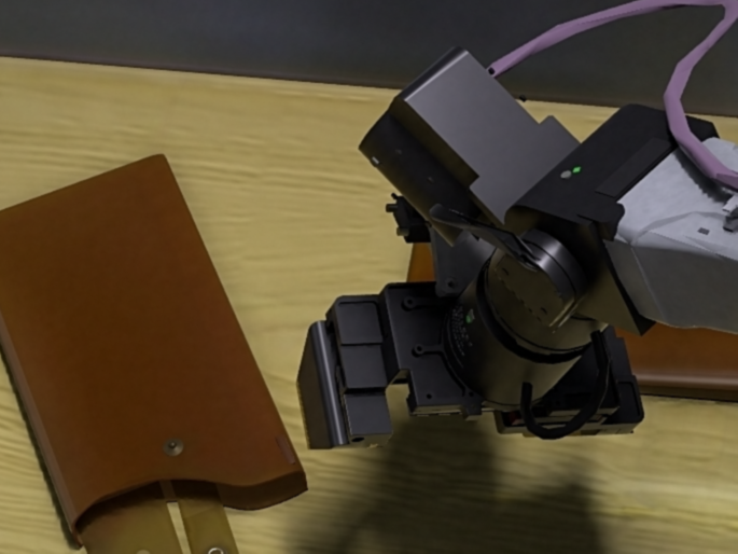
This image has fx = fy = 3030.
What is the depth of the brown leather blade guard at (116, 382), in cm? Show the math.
Physical span ≈ 11.8 cm
Edges: (28, 415), (244, 335)
Apparent span = √((244 - 28)² + (415 - 335)²) = 230 px
Distance from the camera = focal length · physical span / apparent span = 3030 · 11.8 / 230 = 155.5 cm
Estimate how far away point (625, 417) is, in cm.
136.4
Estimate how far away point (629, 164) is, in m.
1.18
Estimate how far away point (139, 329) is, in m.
1.57
